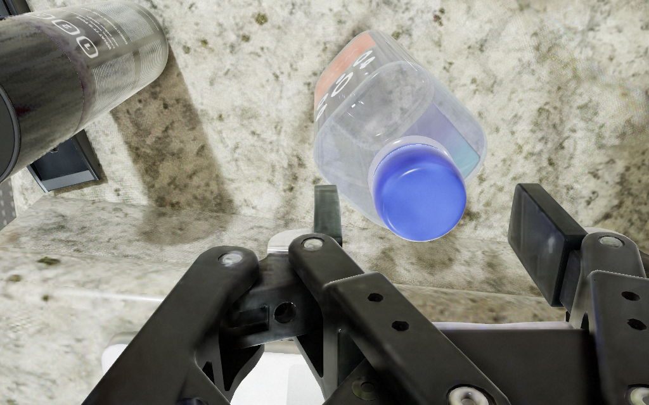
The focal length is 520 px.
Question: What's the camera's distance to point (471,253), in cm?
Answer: 35.4 cm.

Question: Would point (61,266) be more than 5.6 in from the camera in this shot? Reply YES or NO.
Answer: YES.

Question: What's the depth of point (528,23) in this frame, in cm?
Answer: 31.4 cm.

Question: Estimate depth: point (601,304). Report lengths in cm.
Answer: 9.3 cm.

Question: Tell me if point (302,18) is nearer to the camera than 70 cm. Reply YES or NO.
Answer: YES.

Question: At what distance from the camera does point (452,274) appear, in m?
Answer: 0.325 m.

